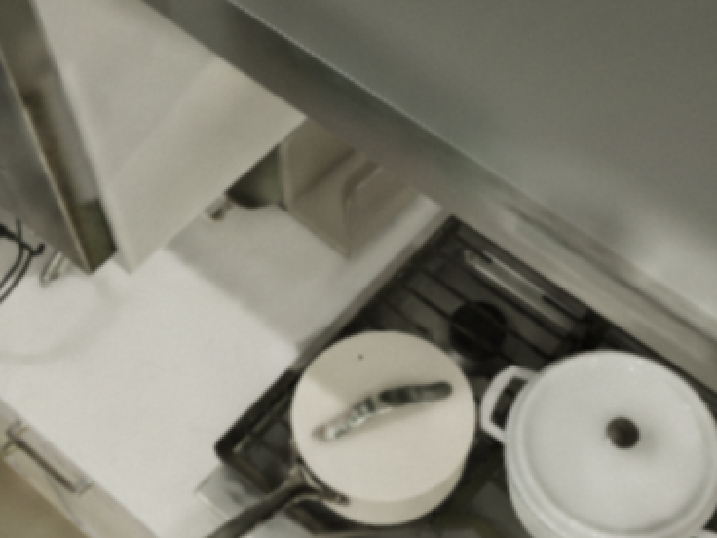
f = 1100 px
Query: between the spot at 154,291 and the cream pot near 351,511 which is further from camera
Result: spot at 154,291
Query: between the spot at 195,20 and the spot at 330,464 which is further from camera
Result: spot at 330,464
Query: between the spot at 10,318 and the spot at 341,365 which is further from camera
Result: spot at 10,318
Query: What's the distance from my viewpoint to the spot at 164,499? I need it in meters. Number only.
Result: 1.34
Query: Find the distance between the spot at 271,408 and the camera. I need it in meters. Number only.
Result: 1.36
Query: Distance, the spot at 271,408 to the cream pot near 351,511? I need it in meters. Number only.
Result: 0.20
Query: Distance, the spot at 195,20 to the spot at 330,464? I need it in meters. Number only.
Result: 0.64
